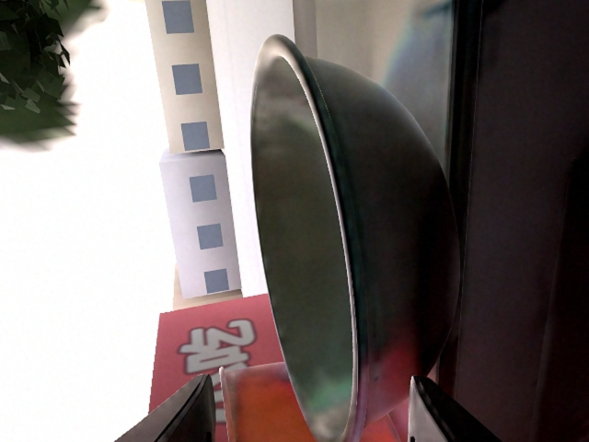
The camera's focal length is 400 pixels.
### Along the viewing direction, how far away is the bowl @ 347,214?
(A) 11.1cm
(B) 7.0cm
(A) 11.1cm

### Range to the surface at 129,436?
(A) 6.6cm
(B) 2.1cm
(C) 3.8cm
(A) 6.6cm

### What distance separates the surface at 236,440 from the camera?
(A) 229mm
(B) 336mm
(A) 229mm

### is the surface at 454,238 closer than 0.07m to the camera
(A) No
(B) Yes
(A) No

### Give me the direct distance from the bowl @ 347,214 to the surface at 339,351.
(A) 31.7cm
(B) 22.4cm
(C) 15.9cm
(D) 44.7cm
(C) 15.9cm

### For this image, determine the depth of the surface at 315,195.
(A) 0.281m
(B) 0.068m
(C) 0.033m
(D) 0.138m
(A) 0.281m

